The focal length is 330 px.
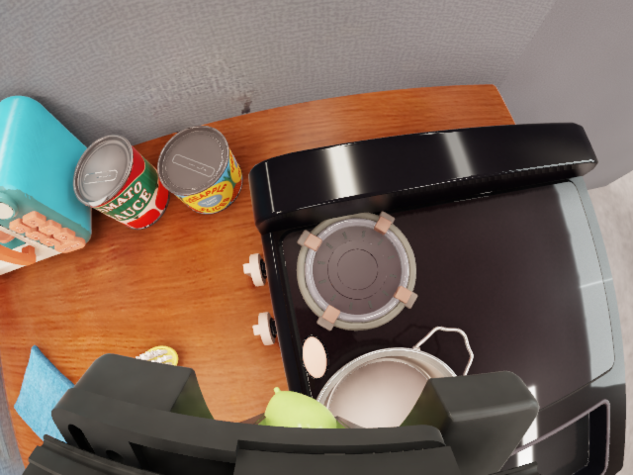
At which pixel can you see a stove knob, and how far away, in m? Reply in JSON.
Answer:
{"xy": [257, 279], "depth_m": 0.252}

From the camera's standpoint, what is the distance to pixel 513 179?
0.227 meters

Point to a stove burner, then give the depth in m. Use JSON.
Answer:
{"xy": [357, 256], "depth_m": 0.235}

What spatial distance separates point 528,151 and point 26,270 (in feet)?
1.825

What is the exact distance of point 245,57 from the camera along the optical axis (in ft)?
0.826

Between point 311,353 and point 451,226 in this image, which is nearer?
point 311,353

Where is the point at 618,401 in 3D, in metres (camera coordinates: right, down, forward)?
(0.305, 0.165, 0.196)

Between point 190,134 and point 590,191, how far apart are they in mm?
1593

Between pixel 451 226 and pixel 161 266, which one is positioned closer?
pixel 451 226

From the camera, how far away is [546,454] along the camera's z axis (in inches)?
8.37

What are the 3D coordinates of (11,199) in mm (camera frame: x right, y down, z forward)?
(-238, -30, 173)

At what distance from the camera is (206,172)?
0.261m

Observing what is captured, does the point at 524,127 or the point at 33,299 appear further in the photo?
the point at 33,299

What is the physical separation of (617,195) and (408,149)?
1654 millimetres

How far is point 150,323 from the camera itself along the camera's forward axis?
0.922ft

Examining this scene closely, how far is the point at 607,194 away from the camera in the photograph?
109.0 centimetres

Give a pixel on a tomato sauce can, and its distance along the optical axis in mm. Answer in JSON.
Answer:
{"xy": [139, 178], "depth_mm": 251}

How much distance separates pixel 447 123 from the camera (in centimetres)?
32.6

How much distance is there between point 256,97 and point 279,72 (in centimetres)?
4.1

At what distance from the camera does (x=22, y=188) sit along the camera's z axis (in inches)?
7.08
